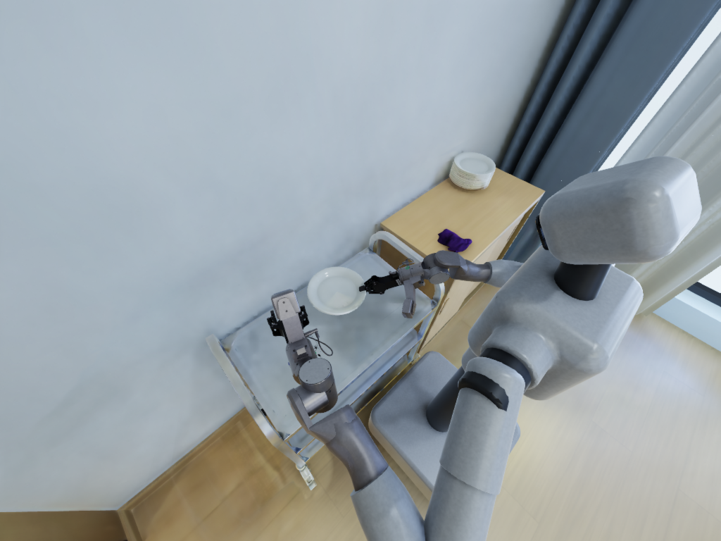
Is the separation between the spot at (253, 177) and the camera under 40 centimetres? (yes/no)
no
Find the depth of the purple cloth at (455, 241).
118.9 centimetres
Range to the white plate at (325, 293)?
99.5 centimetres
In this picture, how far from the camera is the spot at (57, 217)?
51.4 centimetres
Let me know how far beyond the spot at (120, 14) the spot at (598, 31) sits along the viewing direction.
81.9 centimetres
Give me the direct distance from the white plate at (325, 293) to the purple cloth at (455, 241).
57.5 centimetres
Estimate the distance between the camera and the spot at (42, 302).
57.5 centimetres
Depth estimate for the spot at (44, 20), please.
38.5 centimetres
